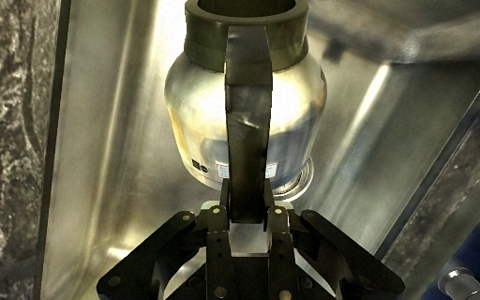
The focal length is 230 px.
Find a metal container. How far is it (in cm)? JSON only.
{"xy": [242, 106], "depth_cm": 12.2}
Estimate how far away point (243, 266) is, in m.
0.113
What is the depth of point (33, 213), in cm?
25.5
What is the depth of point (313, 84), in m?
0.199
